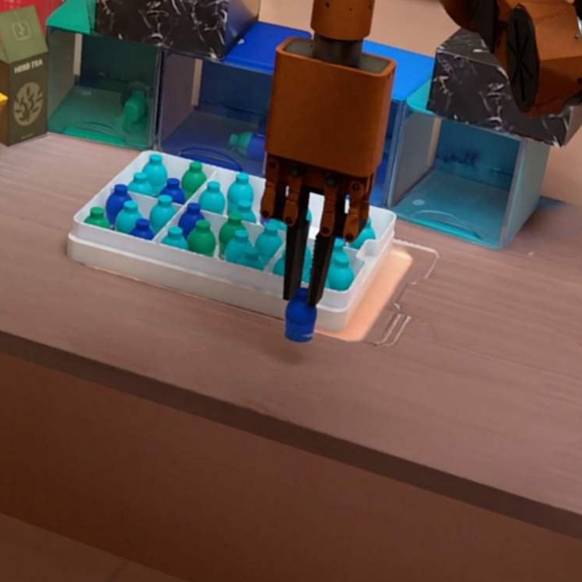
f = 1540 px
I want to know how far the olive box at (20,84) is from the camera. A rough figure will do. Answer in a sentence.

I'd say 1.5 meters.

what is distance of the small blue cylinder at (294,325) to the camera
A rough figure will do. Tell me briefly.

1.2 meters from the camera.

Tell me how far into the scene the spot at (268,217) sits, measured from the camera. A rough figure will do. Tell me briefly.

1.2 meters from the camera.

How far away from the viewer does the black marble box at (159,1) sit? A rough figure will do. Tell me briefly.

Roughly 1.4 meters from the viewpoint.

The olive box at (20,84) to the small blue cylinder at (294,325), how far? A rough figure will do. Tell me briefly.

About 0.4 meters apart.

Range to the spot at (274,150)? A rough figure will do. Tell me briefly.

Approximately 1.1 meters.

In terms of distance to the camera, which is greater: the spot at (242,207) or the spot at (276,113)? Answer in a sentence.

That's the spot at (242,207).

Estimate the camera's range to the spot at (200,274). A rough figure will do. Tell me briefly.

Roughly 1.3 meters.

